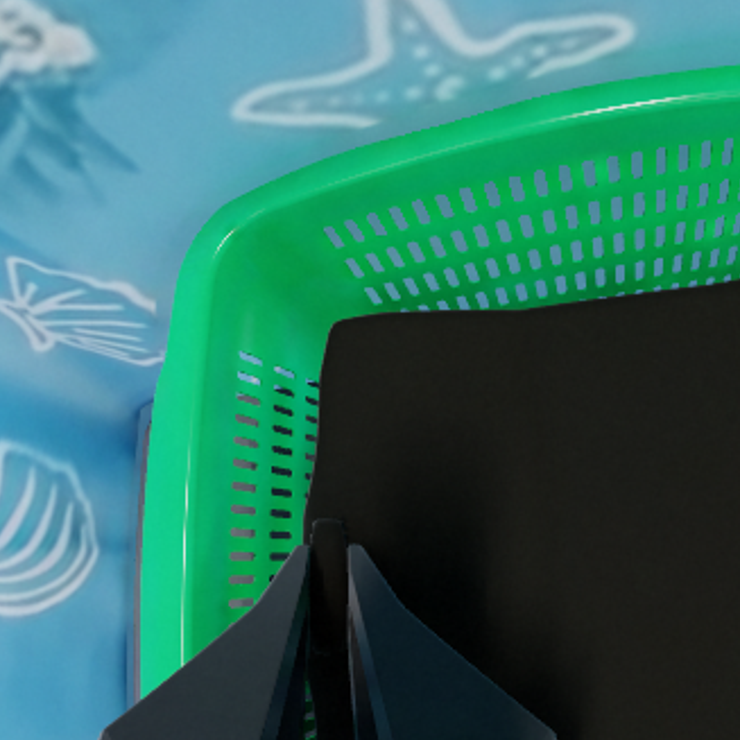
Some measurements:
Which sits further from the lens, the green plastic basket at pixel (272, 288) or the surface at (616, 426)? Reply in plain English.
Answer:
Seen from the camera, of the surface at (616, 426) and the green plastic basket at pixel (272, 288) the further one is the green plastic basket at pixel (272, 288).
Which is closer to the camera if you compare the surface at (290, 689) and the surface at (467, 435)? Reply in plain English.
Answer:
Weighing the surface at (290, 689) against the surface at (467, 435) for camera distance, the nearer is the surface at (290, 689).
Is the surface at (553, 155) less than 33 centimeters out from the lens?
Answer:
Yes
